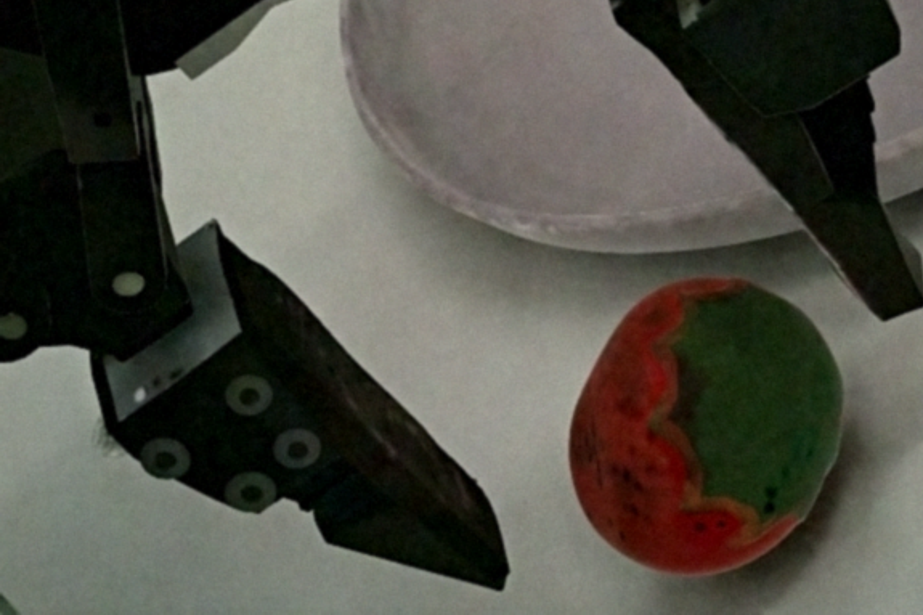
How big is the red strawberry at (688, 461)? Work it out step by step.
Physical size ≈ 4.5 cm
Edge pixels: (637, 562), (776, 293)
Size in pixels = √((776 − 637)² + (562 − 293)²) = 303 px
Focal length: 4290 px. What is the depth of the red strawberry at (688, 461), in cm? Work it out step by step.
Depth = focal length × physical size / size in pixels = 4290 × 4.5 / 303 = 63.7 cm
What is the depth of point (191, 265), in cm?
61.5
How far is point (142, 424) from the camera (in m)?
0.612
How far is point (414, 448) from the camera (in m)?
0.628
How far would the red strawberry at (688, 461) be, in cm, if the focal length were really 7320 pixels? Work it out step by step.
Depth = focal length × physical size / size in pixels = 7320 × 4.5 / 303 = 108.7 cm
